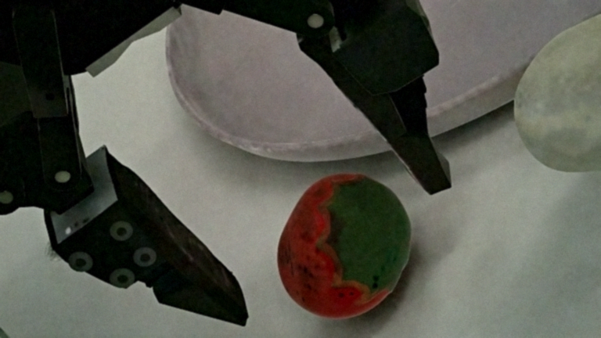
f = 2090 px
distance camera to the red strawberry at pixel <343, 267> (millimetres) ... 620
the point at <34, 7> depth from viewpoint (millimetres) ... 555
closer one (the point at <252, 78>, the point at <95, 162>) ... point at <95, 162>
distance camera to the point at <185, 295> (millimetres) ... 630
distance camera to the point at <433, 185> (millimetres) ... 617
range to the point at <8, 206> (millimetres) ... 599
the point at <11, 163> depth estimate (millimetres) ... 599
